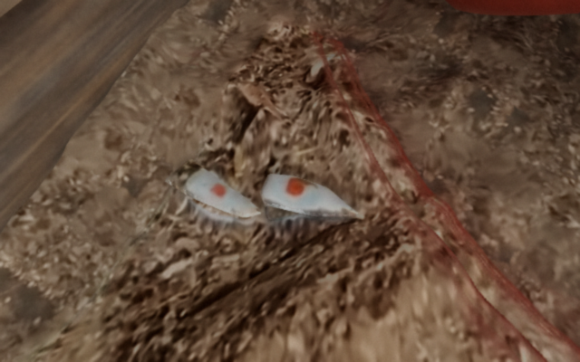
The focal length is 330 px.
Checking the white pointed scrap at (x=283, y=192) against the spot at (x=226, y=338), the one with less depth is the spot at (x=226, y=338).
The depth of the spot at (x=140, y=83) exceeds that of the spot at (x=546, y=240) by three inches.
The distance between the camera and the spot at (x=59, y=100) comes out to eleven inches.
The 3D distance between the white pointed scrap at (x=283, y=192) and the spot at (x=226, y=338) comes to five inches.
